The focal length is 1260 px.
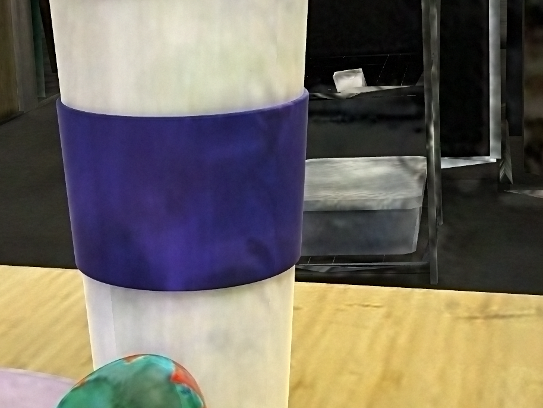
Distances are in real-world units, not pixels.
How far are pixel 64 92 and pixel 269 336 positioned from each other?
10.6 cm

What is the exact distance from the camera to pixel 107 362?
0.43 meters

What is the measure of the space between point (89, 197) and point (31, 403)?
0.08m

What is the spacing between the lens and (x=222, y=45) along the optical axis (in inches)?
15.08

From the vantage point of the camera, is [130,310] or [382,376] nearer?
[130,310]

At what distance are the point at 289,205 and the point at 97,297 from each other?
0.07 m

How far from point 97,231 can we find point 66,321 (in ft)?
0.53

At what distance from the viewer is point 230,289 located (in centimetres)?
40.8

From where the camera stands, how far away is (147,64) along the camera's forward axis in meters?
0.38

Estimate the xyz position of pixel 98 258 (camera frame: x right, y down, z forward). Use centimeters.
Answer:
(-5.7, 1.8, 41.1)

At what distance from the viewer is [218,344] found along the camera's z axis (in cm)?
41.2

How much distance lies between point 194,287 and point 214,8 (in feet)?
0.29

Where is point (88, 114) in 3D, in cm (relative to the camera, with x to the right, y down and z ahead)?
(-5.7, -2.8, 39.5)

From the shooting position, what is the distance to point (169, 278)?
0.40 meters

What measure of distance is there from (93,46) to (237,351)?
11.0 cm

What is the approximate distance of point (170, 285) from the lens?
402 millimetres

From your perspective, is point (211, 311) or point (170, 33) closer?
point (170, 33)

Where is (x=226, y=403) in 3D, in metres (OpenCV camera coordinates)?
(-0.015, 0.067, 0.420)

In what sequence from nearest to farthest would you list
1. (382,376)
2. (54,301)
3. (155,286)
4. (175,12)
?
(175,12) < (155,286) < (382,376) < (54,301)

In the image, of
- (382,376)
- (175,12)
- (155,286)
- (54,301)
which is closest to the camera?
(175,12)

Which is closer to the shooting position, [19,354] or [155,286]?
[155,286]

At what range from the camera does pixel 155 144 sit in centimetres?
38.8

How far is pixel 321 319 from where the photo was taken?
1.826 feet
